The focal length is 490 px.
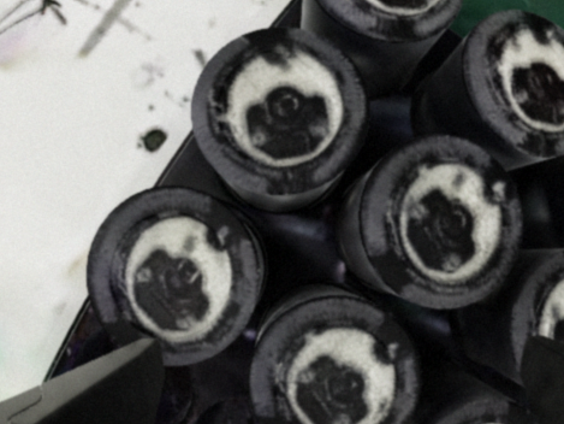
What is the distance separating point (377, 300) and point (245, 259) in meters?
0.090

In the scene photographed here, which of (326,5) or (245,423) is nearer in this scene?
(326,5)

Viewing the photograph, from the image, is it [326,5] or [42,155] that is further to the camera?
[42,155]

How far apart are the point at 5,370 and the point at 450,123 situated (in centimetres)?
27.5

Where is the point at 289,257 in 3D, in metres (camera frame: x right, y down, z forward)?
(0.003, 0.021, 0.226)

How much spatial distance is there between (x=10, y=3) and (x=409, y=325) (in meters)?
0.313

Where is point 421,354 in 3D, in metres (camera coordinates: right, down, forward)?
(0.068, 0.068, 0.223)

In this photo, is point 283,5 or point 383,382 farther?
point 283,5

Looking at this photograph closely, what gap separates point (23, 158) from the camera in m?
0.261

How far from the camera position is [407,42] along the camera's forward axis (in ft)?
0.550

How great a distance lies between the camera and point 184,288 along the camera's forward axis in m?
0.161

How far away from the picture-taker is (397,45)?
6.67 inches

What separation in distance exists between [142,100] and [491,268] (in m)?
0.201

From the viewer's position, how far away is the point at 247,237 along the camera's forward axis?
6.31 inches

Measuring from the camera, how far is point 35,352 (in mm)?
251

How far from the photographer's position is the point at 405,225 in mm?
163

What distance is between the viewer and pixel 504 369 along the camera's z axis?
0.174 metres
